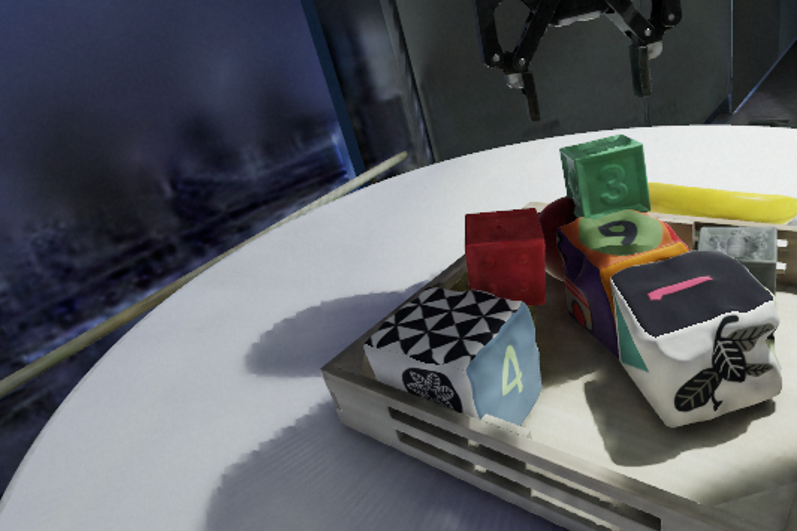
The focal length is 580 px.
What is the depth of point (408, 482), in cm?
36.8
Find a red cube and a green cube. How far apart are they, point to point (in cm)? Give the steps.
Red cube: at (506, 237), depth ≈ 40.3 cm
Green cube: at (612, 186), depth ≈ 44.5 cm
Difference across the image ≈ 9.3 cm
Depth difference = 44.5 − 40.3 = 4.2 cm
Total distance = √(difference across the image² + depth difference²) = √(9.3² + 4.2²) = 10.2 cm
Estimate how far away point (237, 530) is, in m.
0.362
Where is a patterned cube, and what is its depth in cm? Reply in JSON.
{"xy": [492, 346], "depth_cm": 34.7}
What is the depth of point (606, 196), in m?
0.447
